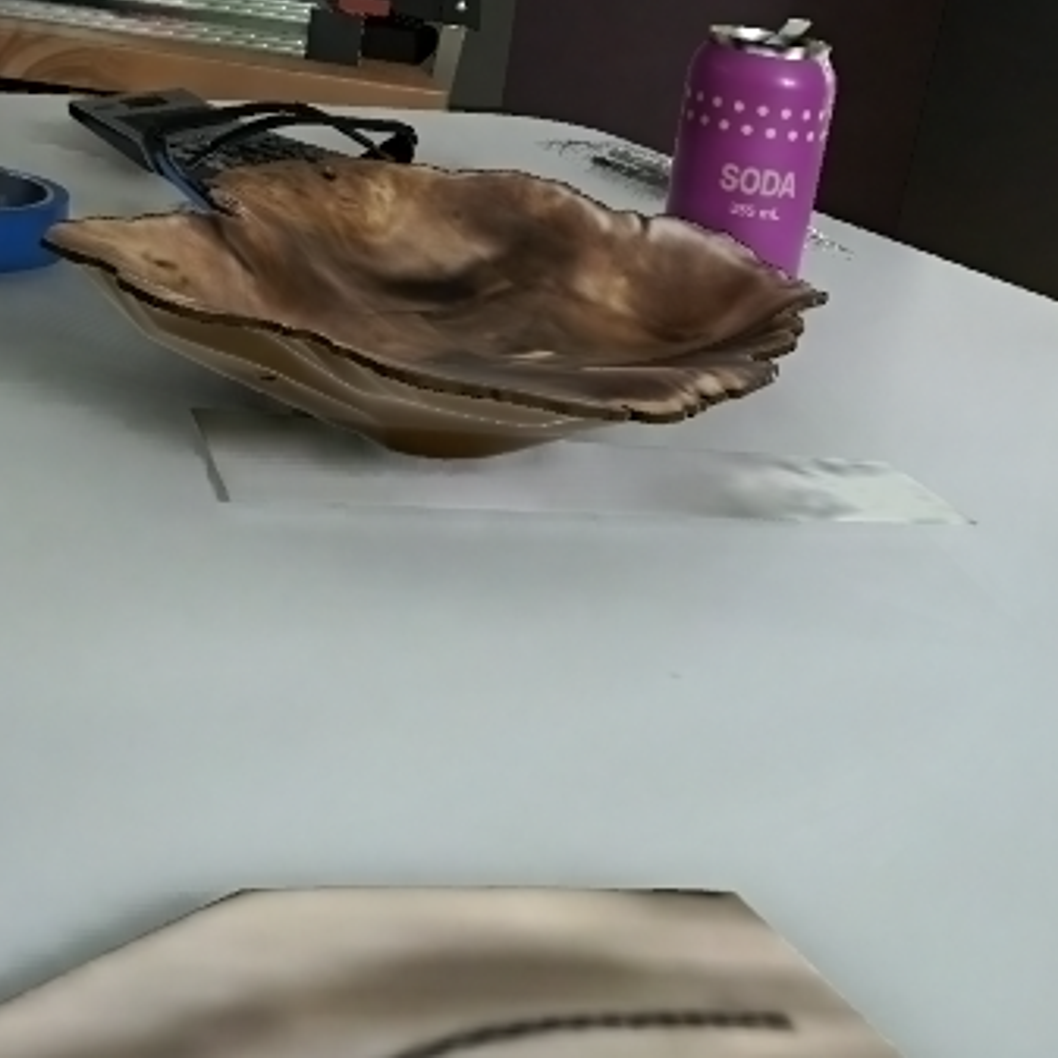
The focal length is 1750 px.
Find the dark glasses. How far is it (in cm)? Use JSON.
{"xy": [400, 142], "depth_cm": 83.0}
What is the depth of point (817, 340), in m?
0.776
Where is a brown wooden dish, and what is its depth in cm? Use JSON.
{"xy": [491, 306], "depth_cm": 68.6}
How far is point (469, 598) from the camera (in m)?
0.469
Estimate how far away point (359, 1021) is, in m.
0.283
